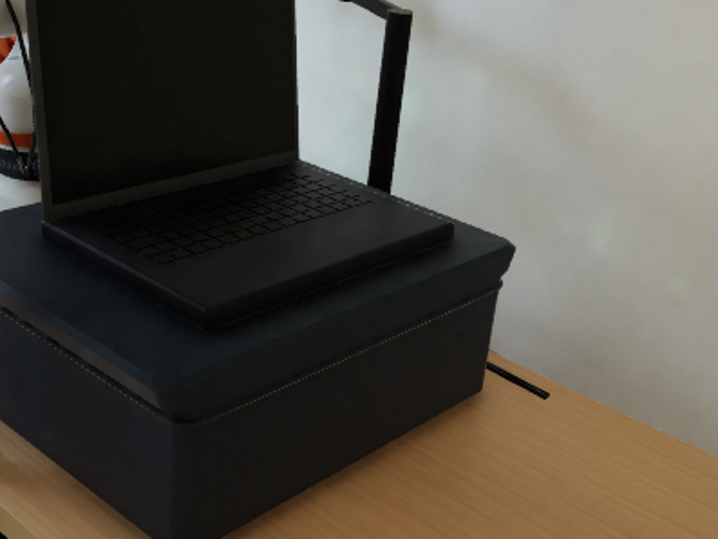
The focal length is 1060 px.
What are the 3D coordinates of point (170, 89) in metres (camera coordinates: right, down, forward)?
(-0.199, -0.191, 1.111)

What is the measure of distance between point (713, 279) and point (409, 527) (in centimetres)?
62.9

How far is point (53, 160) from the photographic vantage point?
1024mm

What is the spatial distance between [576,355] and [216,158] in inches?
26.64

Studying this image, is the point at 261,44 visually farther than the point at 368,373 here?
Yes

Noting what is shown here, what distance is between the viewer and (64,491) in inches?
38.86

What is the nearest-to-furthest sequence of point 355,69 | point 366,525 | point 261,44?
point 366,525
point 261,44
point 355,69

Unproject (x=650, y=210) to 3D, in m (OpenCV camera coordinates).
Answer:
(0.398, -0.081, 1.436)

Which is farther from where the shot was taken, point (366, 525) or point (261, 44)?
point (261, 44)

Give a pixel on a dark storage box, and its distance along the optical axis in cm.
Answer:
(160, 444), 88.0 cm

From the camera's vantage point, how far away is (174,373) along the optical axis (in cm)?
83.9

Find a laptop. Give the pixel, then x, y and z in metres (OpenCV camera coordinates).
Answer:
(185, 216), at (-0.177, -0.055, 1.082)

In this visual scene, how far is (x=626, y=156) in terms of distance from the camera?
1.44m

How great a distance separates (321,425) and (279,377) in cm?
9.5

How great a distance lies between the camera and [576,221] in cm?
152.5

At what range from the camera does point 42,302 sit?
3.042 ft

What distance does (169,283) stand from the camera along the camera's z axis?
3.075 feet

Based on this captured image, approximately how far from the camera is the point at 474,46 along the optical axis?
1.58 m

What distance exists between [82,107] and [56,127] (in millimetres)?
34
